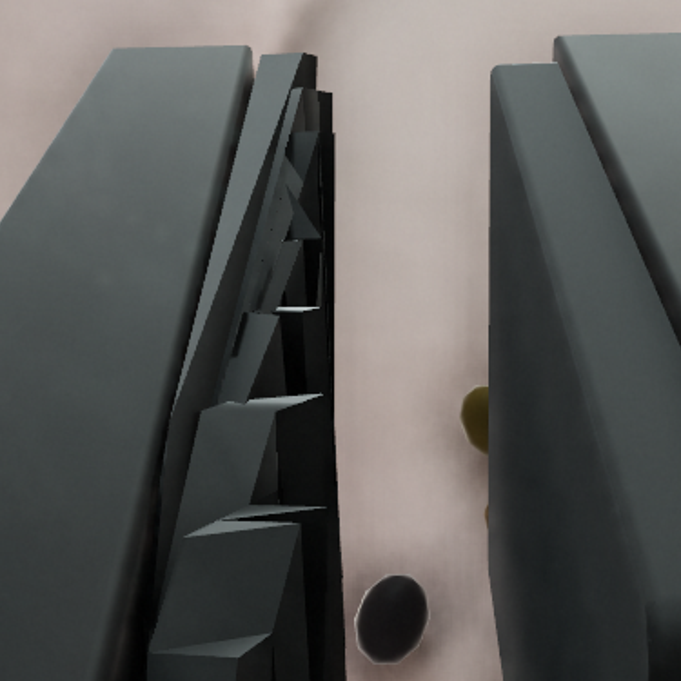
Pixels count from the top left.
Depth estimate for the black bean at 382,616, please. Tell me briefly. 0.104 m from the camera.
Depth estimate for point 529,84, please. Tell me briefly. 0.072 m from the camera.
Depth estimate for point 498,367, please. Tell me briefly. 0.075 m from the camera.
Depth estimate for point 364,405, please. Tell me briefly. 0.113 m from the camera.
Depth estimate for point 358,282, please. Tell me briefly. 0.115 m from the camera.
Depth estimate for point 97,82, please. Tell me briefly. 0.071 m from the camera.
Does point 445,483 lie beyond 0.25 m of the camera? No.
